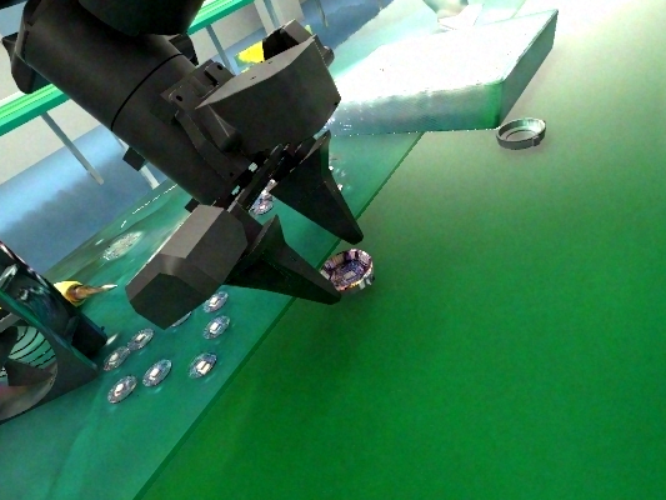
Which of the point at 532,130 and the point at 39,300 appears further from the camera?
the point at 532,130

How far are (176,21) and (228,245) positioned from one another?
0.101 meters

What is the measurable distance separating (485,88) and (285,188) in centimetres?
20.8

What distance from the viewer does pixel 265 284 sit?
240mm

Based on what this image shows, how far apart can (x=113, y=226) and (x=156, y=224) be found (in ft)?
0.266

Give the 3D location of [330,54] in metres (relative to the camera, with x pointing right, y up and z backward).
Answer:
(-0.001, 0.101, -0.208)

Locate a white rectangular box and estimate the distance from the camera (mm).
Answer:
[481, 95], 357 mm

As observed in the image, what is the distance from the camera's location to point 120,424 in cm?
25.8

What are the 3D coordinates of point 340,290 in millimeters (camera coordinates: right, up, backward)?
(5, -26, -260)

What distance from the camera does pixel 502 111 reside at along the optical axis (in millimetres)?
359

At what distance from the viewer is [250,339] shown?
10.73 inches

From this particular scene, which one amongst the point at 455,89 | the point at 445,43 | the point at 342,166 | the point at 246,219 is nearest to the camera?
the point at 246,219

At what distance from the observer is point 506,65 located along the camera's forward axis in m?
0.365

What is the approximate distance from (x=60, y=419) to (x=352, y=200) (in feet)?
0.881

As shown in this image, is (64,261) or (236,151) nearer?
(236,151)

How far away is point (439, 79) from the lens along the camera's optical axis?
395mm

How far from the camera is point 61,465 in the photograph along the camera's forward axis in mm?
250

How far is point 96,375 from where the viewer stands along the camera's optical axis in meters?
0.297
